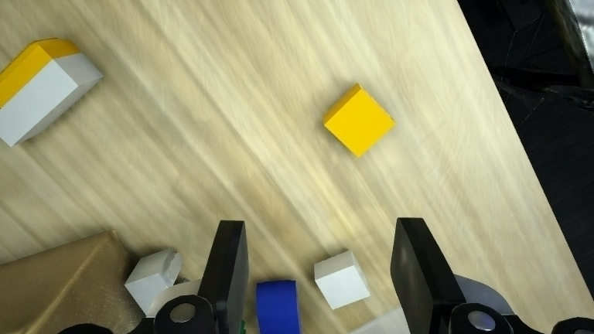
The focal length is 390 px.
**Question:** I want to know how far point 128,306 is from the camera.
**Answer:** About 0.287m

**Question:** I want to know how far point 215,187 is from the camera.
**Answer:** About 0.287m

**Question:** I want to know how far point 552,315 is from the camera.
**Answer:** About 0.330m

